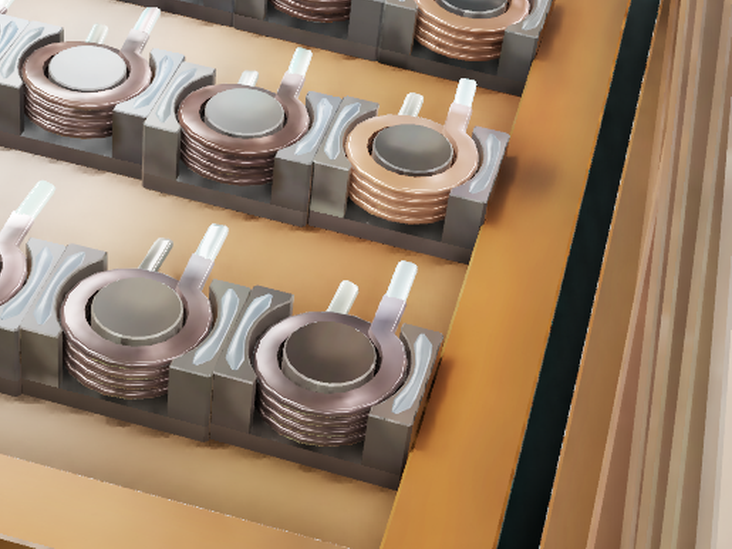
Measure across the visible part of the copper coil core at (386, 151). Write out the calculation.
Real size ≈ 3.3 cm
Opposite edges: (325, 136), (498, 180)
Size in the image = √((498 - 325)² + (180 - 136)²) = 179 px
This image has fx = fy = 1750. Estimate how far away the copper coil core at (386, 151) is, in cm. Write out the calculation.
Distance from the camera = focal length × real size / size in the image = 1750 × 3.3 / 179 = 32.3 cm
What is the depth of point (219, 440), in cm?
28.4
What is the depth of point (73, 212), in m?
0.33
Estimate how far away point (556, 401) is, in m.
0.32
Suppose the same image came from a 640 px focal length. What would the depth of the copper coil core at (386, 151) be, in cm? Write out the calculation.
Distance from the camera = focal length × real size / size in the image = 640 × 3.3 / 179 = 11.8 cm
